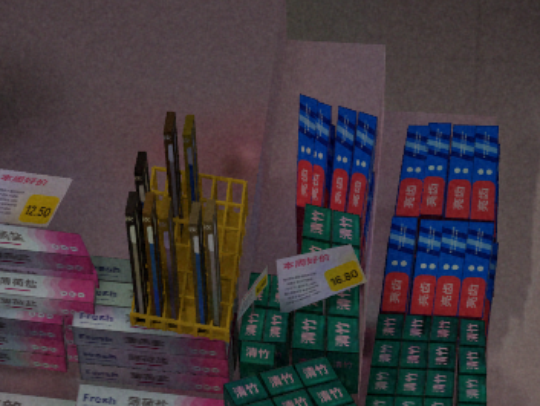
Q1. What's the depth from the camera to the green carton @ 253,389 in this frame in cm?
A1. ~298 cm

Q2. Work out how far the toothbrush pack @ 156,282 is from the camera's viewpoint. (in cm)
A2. ~296 cm

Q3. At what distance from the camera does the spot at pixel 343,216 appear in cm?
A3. ~322 cm

